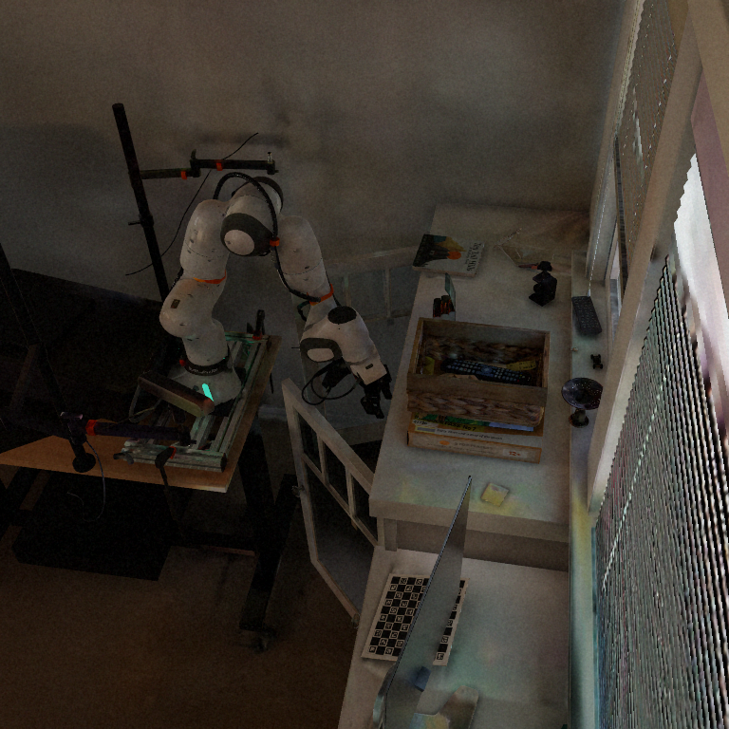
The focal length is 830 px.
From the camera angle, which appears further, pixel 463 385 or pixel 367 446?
pixel 367 446

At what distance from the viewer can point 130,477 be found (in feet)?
7.202

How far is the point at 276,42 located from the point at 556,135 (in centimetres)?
83.8

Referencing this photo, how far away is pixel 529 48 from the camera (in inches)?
87.08

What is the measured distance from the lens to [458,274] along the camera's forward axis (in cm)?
231.8

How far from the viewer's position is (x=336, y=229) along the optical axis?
2.741 m

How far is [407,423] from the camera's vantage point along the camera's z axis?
1.929 meters

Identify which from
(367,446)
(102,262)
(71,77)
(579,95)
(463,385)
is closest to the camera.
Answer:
(463,385)

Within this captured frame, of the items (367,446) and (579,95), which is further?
(367,446)

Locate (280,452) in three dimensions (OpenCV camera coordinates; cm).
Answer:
(-33.5, 35.1, 329.9)

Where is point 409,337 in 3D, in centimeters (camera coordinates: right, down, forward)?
(11.7, -7.0, 214.5)

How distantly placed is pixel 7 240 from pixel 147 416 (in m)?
1.180

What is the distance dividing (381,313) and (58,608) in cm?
150.1

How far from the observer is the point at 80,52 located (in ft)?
8.103

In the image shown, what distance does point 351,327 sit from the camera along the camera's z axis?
6.659ft

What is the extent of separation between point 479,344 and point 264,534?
120.0cm

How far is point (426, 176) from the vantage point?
253.9 cm
